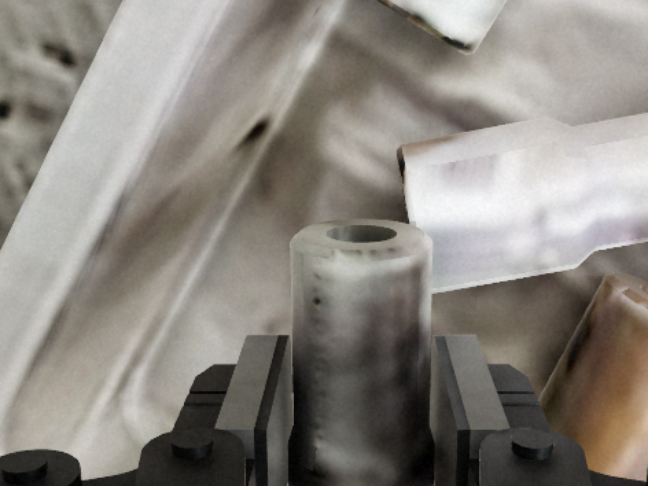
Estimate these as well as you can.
i need the depth for the bright socket at (541, 221)
Give it in mm.

Around 156 millimetres

Given the silver socket at (335, 433) and pixel (519, 304), return the one farther from the camera.

Pixel (519, 304)

Need depth of pixel (460, 36) from the camera. Give it in mm.

Around 152 millimetres

How far off is the silver socket at (335, 433) from the bright socket at (541, 221)? Give it in mm.

Around 47 millimetres

Tell me if pixel (85, 445) is beyond 300 millimetres from the camera. Write 1 for yes and 0 for no.

0

